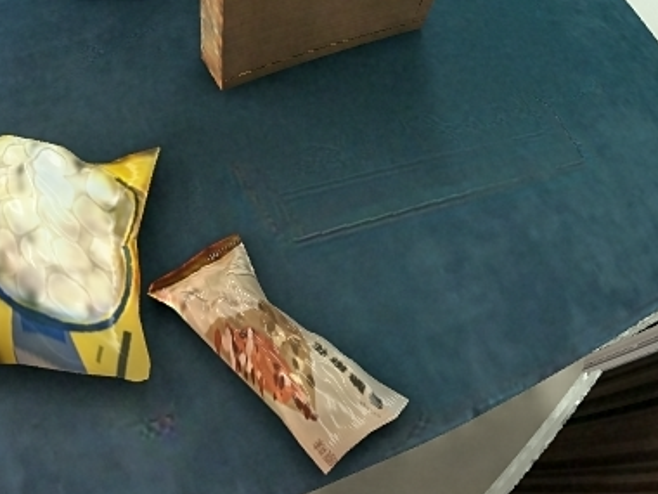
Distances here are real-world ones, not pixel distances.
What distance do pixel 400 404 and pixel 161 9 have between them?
41.3 cm

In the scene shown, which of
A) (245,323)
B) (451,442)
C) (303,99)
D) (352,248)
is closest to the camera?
(245,323)

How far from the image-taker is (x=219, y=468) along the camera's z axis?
0.29 m

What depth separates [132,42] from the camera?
1.383ft

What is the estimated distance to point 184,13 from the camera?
17.52 inches

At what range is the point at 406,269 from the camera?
37.1cm

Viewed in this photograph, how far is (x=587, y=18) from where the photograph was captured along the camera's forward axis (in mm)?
561

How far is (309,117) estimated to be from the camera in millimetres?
414

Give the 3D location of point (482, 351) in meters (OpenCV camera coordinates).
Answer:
(0.111, 0.076, 0.354)

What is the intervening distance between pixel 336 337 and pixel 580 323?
20.1cm

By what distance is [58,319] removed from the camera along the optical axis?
283mm

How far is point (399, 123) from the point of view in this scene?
42.7 cm

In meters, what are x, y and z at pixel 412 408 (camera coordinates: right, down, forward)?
(0.055, 0.109, 0.330)

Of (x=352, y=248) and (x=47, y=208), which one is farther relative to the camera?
(x=352, y=248)

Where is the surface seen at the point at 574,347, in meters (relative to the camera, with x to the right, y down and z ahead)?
(0.193, 0.080, 0.366)

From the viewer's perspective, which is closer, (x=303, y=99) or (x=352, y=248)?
(x=352, y=248)

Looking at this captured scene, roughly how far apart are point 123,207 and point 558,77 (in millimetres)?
449

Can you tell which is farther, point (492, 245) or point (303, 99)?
point (303, 99)

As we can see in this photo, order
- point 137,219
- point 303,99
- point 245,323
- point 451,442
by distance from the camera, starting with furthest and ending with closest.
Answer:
point 451,442
point 303,99
point 137,219
point 245,323

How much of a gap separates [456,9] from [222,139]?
0.31m

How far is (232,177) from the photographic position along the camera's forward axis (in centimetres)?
38.0

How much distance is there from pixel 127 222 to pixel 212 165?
8.2 cm

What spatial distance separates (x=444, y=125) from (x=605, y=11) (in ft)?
1.25
